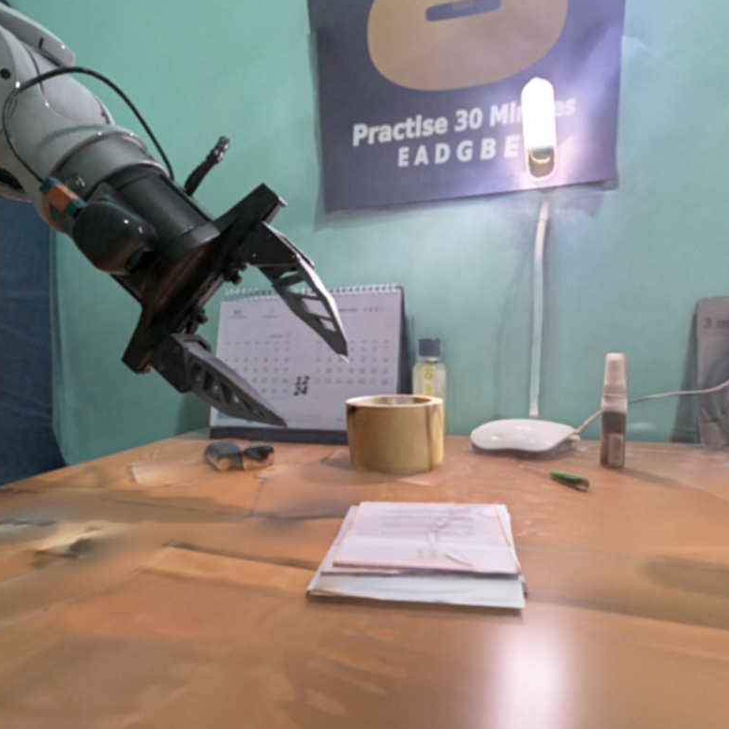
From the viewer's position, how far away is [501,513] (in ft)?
1.178

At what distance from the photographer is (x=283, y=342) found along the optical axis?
0.669 m

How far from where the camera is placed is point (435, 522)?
332 millimetres

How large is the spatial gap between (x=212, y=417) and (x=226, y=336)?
0.349ft

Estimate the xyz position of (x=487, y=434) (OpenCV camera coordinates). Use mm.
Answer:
(133, 77, 563)

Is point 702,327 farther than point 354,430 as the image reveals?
Yes

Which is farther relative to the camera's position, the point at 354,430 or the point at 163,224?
the point at 354,430

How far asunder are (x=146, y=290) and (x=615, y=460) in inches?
16.75

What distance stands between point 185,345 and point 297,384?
314 millimetres

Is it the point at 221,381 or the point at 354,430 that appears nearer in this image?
the point at 221,381

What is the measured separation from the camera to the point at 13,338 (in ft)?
2.425

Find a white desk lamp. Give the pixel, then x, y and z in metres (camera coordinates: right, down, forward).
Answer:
(527, 437), at (0.168, 0.076, 0.535)

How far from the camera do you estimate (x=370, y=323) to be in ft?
2.089

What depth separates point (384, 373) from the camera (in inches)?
24.39

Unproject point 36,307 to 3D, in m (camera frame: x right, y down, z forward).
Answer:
(-0.472, -0.079, 0.777)

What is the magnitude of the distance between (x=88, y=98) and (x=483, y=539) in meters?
0.391

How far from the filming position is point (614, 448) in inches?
19.18

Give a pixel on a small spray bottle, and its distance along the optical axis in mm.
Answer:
(617, 422), 485 mm

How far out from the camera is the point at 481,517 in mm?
337

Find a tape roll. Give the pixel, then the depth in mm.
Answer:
[380, 443], 488 mm
